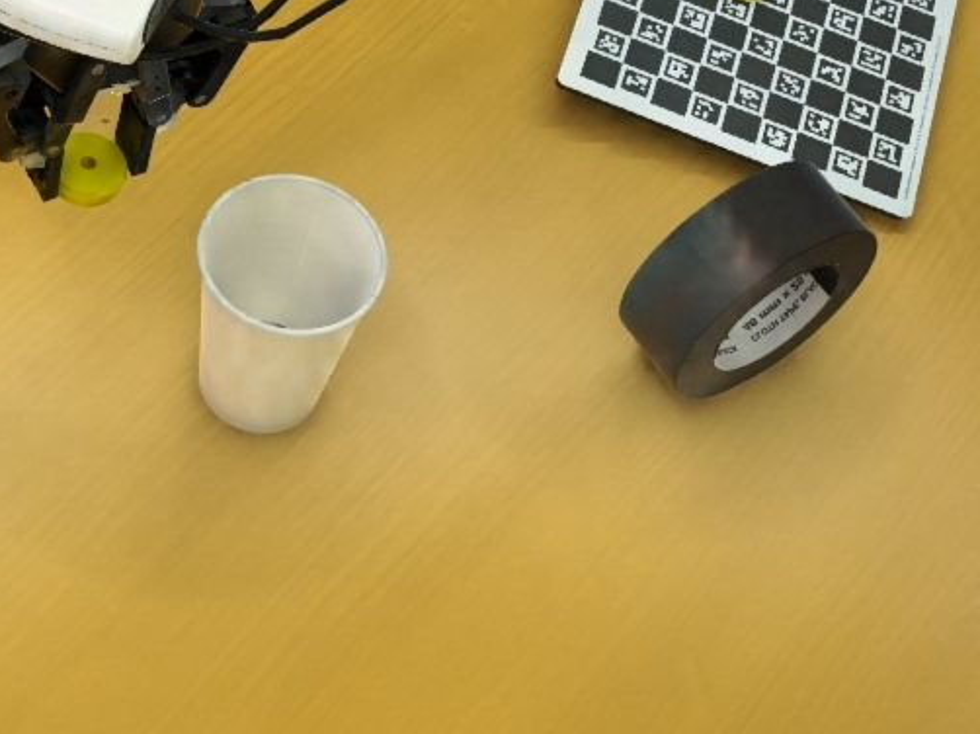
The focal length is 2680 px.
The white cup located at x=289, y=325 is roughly 0.08 metres across.
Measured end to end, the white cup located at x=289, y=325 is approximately 0.13 metres.
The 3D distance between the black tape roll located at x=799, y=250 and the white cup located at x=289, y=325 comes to 0.25 metres.
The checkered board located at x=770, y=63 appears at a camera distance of 1.47 metres.
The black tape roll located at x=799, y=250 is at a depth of 1.26 metres.
